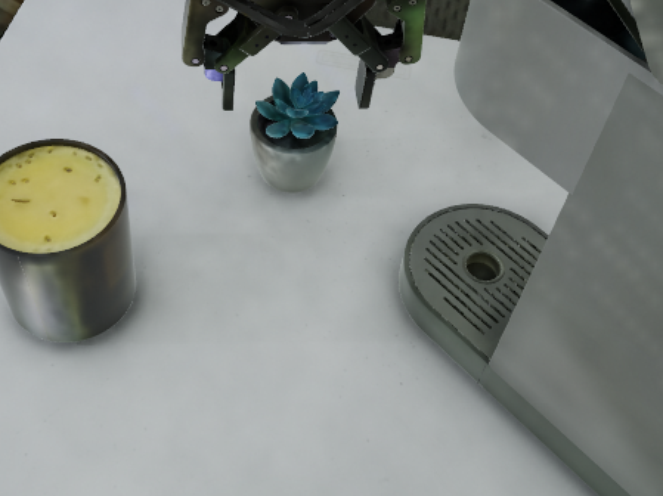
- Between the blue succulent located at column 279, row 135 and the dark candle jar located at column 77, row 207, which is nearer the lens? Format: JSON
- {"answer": "dark candle jar"}
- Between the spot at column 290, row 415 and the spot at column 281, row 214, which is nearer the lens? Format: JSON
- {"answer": "spot at column 290, row 415"}
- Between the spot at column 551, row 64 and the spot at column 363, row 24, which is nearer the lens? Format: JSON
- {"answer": "spot at column 551, row 64"}
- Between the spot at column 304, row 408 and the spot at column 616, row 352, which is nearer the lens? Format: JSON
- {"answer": "spot at column 616, row 352"}
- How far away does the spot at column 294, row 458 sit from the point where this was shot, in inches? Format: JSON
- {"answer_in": 21.5}
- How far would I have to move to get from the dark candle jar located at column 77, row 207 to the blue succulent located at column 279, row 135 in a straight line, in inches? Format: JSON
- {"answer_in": 6.0}
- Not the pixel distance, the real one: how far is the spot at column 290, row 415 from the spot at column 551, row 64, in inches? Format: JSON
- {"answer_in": 10.8}
